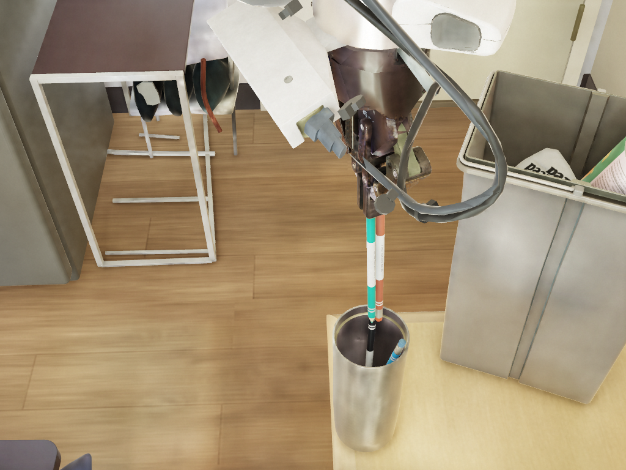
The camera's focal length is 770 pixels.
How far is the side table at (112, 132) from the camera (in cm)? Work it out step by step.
True size ≈ 32.6 cm
Endpoints: (51, 139), (193, 125)
Size in the image = √((193 − 51)² + (139 − 125)²) = 143 px
Distance = focal length × true size ÷ size in the image = 770 × 32.6 ÷ 143 = 175.5 cm
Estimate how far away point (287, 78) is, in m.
0.468
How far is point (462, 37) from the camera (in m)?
0.472
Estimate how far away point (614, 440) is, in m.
0.913
